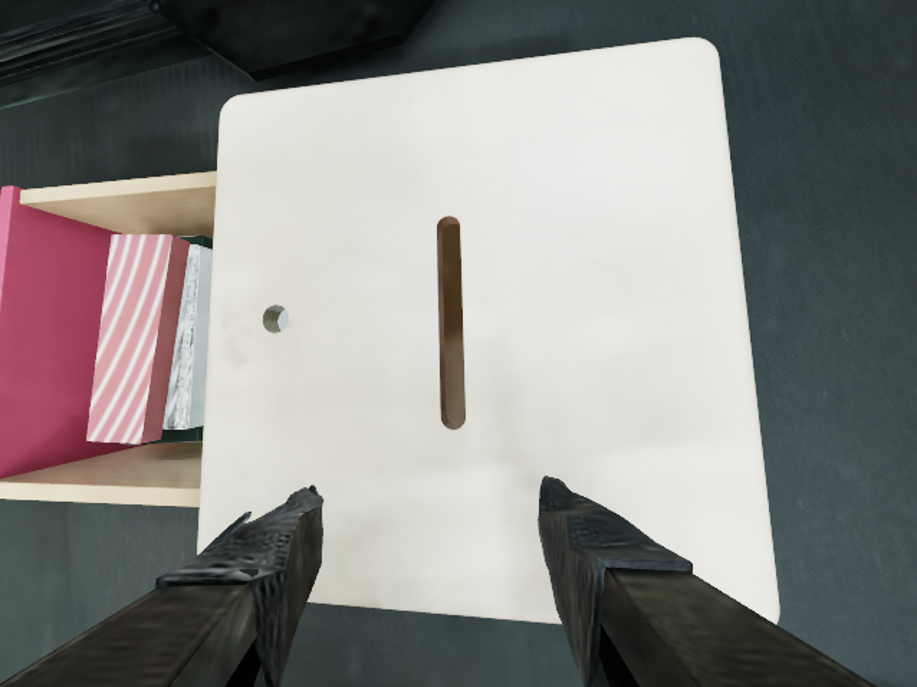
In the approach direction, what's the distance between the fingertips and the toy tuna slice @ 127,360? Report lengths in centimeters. Approx. 7.9 centimeters.
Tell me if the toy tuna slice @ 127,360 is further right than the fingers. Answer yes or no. No.
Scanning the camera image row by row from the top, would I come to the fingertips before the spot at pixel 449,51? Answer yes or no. No.
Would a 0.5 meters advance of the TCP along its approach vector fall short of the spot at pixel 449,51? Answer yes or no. No.
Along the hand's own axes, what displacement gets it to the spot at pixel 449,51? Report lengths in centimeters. Right: 1.0 centimeters, up: 10.0 centimeters, forward: 21.6 centimeters.
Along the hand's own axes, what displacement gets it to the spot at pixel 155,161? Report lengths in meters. Left: 0.163 meters, up: 0.040 meters, forward: 0.223 meters.
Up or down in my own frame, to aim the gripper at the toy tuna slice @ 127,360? Down.
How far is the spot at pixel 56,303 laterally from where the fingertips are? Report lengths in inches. Left: 5.9 inches.
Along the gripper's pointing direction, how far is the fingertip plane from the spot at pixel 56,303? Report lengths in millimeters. Approx. 107 millimeters.
